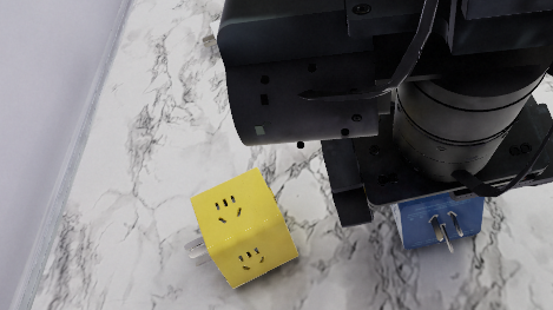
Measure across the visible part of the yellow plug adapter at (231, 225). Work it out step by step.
Actual size ≈ 7.8 cm
Endpoints: (212, 187), (256, 276)
Size in the image = √((256 - 212)² + (276 - 187)²) = 99 px
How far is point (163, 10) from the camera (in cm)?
71.2
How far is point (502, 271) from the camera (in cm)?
35.1
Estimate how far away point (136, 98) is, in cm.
58.3
